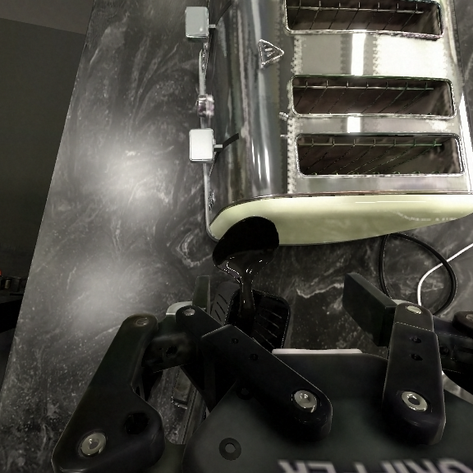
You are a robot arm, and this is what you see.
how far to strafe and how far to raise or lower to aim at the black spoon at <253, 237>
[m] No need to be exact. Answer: Needs 0.00 meters left and 0.01 meters up to point at the black spoon at <253, 237>.
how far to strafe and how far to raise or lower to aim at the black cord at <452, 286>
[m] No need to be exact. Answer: Needs 0.30 meters right and 0.10 meters down to point at the black cord at <452, 286>.
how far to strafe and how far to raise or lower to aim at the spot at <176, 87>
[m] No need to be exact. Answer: Needs 0.10 meters left and 0.18 meters up to point at the spot at <176, 87>.
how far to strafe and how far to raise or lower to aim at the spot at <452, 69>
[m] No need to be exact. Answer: Needs 0.17 meters right and 0.15 meters up to point at the spot at <452, 69>.
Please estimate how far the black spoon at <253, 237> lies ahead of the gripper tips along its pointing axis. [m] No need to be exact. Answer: 0.06 meters forward.
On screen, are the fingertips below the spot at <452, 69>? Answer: Yes.
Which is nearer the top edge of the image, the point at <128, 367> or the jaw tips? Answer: The jaw tips are closer to the top edge than the point at <128, 367>.
